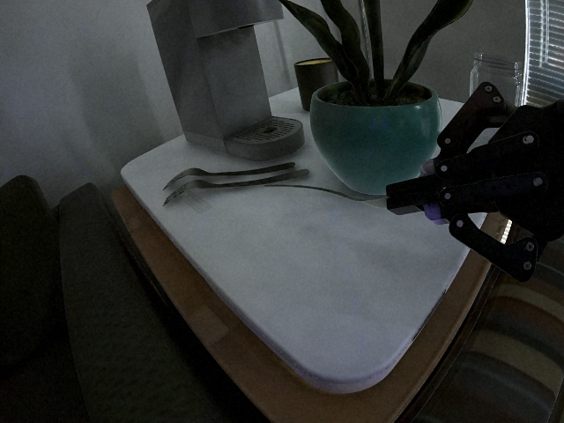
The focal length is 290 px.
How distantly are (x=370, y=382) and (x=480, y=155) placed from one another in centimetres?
16.0

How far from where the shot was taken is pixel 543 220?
10.9 centimetres

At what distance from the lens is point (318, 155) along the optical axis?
1.312ft

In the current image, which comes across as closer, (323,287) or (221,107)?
(323,287)

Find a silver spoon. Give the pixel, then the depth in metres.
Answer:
[377,203], 0.197 metres

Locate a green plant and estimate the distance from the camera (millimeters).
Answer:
(349, 131), 240 millimeters

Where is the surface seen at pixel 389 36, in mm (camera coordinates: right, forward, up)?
(403, 887, 653)

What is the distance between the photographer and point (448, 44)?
0.738 metres

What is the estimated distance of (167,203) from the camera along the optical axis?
37.0 cm

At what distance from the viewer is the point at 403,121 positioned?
0.221m

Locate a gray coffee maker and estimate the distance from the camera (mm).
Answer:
[209, 30], 317 mm

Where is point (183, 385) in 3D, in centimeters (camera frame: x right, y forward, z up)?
(-8.9, 21.6, -15.7)

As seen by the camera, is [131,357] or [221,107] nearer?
[131,357]

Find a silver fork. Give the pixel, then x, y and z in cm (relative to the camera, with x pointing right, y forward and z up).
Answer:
(189,172), at (-12.9, 38.8, 5.5)

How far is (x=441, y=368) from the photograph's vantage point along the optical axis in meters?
0.189

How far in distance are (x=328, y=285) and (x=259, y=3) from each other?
32.4cm

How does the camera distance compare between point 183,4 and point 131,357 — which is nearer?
point 131,357

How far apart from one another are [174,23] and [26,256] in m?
0.531

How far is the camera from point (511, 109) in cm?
13.5

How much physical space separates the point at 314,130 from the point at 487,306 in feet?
0.836

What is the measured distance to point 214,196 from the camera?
0.359 m
